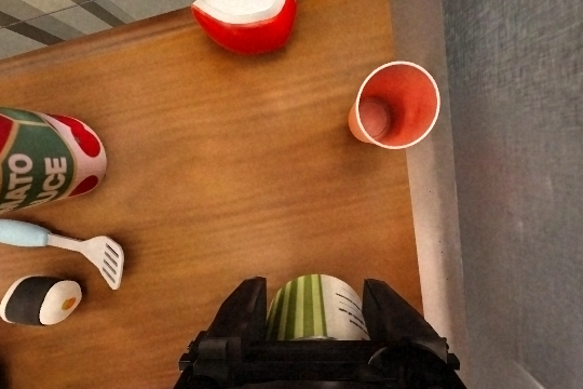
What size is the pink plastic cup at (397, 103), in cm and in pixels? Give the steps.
Real span ~ 5.1 cm
Opposite edges: (379, 145), (415, 64)
Apparent span = sqrt((415 - 379)**2 + (145 - 64)**2) = 89 px
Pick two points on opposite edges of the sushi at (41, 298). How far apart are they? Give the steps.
Real span ~ 3.5 cm
Opposite edges: (41, 275), (41, 326)
Apparent span = 326 - 275 = 51 px
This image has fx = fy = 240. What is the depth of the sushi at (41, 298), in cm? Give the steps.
Distance = focal length * real span / apparent span = 240 * 3.5 / 51 = 16.5 cm
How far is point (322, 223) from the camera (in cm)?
19.0
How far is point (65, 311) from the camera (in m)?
0.183
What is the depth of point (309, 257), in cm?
19.5
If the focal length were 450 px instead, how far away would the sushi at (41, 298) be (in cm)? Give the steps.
Distance = focal length * real span / apparent span = 450 * 3.5 / 51 = 30.9 cm
